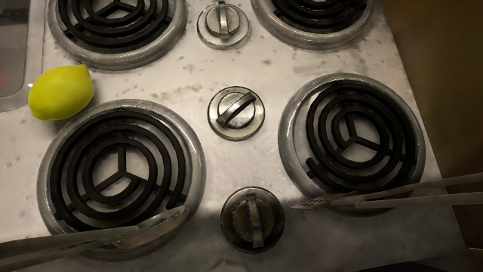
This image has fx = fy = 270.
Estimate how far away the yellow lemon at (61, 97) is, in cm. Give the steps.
True span ≈ 4.0 cm
Endpoints: (52, 68), (68, 117)
Span in the image = √((68 − 52)² + (117 − 68)²) = 52 px
Depth = focal length × true span ÷ span in the image = 270 × 4.0 ÷ 52 = 20.8 cm
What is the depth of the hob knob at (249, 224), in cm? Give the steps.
True span ≈ 3.4 cm
Endpoints: (240, 237), (267, 203)
Span in the image = √((267 − 240)² + (237 − 203)²) = 43 px
Depth = focal length × true span ÷ span in the image = 270 × 3.4 ÷ 43 = 21.3 cm
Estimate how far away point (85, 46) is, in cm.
25.1
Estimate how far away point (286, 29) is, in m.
0.265
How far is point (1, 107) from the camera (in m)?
0.236
